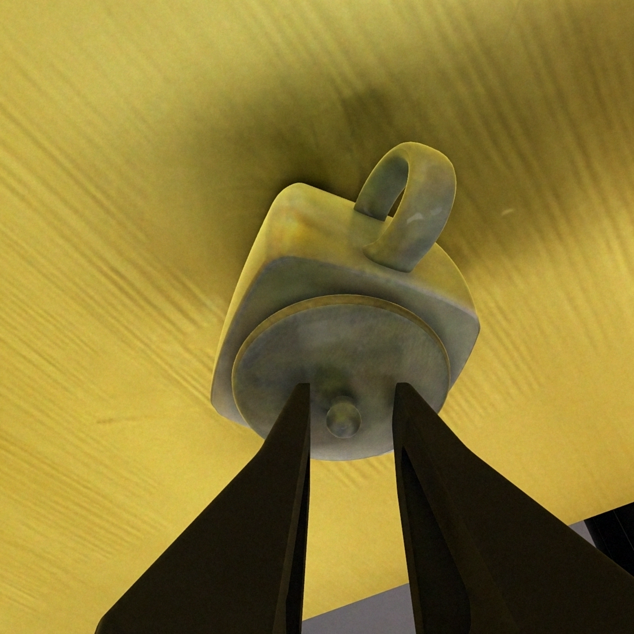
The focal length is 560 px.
Q1. Give the along-axis distance from the fingertip plane to the surface at 97,355.
A. 17 millimeters B. 73 millimeters C. 35 millimeters D. 153 millimeters
A1. B. 73 millimeters

Q2. What is the separation between the fingertips and the surface at 112,573?
A. 252 millimeters B. 740 millimeters C. 432 millimeters D. 1268 millimeters
A2. A. 252 millimeters

Q3. How far must the end effector move forward until its tips are level with the surface at 363,68?
A. 205 millimeters B. 75 millimeters C. 45 millimeters D. 124 millimeters
A3. B. 75 millimeters

Q4. does the gripper's pointing line pass within 30 millimeters of the surface at 363,68
A. Yes B. No
A4. B. No

